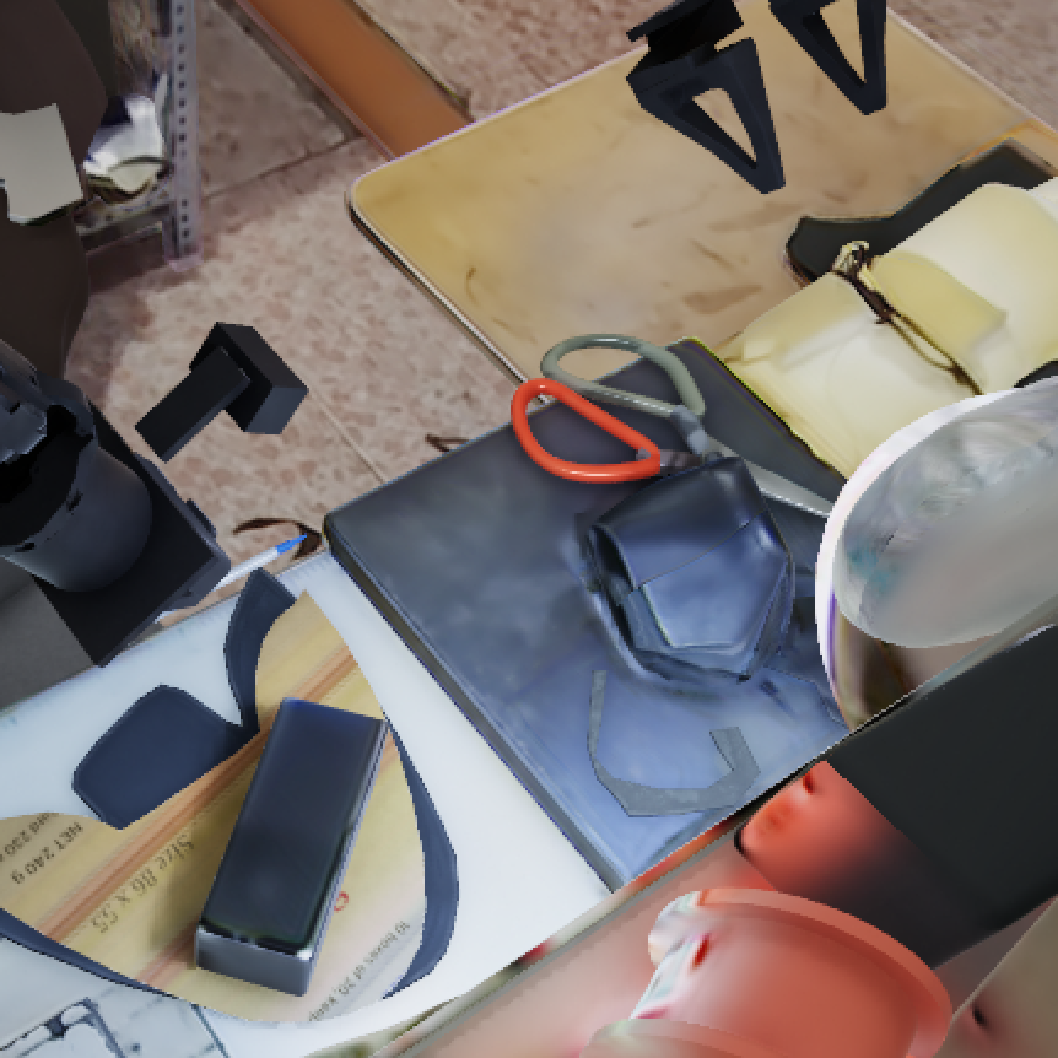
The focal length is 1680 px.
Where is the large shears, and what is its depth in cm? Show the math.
Location: (673, 364)
Endpoints: (513, 423), (699, 392)
Apparent size = sqrt((699 - 513)^2 + (423 - 392)^2) = 189 px
Actual size ≈ 11.1 cm
Depth = focal length * actual size / apparent size = 1680 * 11.1 / 189 = 98.7 cm
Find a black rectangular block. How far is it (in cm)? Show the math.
Location: (317, 767)
Endpoints: (245, 981), (333, 707)
Apparent size = sqrt((333 - 245)^2 + (981 - 707)^2) = 288 px
Actual size ≈ 13.2 cm
Depth = focal length * actual size / apparent size = 1680 * 13.2 / 288 = 77.0 cm
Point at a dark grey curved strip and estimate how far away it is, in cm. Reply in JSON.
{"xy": [742, 781], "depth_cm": 81.9}
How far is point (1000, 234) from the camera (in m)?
1.09
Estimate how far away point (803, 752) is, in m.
0.83
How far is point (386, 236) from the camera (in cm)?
136.1
